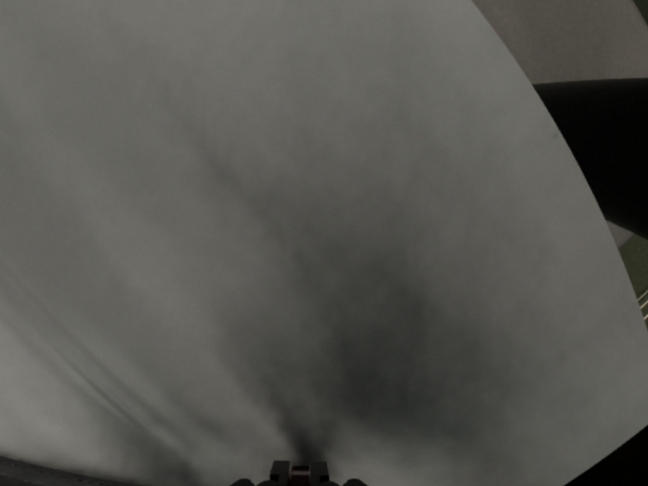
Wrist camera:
Which one is deeper in the image, pixel 275,80 or pixel 529,39? pixel 529,39
Tell me which of pixel 399,301 and pixel 246,39 is more distant from the lens. pixel 399,301
distance camera pixel 168,446
Use mm. 202
Where along the depth axis is pixel 236,179, counting from the camera in mm? 162
Can you tell how far pixel 546,173 is from the camera in mm? 161
